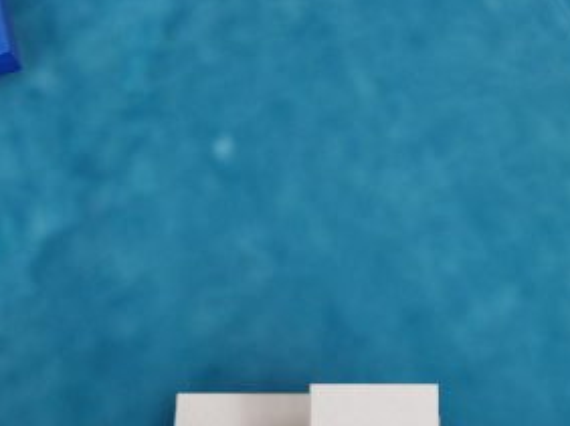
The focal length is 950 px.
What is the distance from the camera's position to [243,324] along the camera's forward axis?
0.206m

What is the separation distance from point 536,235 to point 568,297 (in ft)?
0.052

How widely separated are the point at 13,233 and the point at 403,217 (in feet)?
0.286

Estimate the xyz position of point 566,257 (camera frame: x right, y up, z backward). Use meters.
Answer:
(0.062, -0.010, -0.206)

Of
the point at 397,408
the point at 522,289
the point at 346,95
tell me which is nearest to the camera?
the point at 397,408

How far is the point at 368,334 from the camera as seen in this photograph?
203 mm

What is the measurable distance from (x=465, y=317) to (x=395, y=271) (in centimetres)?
1.9

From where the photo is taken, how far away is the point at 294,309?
0.207 metres

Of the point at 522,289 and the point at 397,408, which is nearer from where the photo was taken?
the point at 397,408

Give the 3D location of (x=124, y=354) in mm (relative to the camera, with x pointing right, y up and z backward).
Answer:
(-34, -30, -206)

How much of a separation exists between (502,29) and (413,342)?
0.081 meters

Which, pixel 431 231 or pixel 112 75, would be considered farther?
pixel 112 75

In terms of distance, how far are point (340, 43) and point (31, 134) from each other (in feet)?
0.247

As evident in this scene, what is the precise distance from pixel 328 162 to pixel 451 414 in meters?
0.064

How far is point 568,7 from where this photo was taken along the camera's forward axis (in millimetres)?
231

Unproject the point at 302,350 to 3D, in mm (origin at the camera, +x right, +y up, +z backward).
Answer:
(4, -29, -203)

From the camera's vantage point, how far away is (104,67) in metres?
0.234

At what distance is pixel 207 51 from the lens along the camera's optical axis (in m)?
0.233

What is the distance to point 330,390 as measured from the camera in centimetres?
12.8

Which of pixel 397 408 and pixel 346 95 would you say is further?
pixel 346 95

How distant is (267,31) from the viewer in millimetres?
234

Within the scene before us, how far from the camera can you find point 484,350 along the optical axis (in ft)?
0.656

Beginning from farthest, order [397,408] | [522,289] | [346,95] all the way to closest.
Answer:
[346,95]
[522,289]
[397,408]
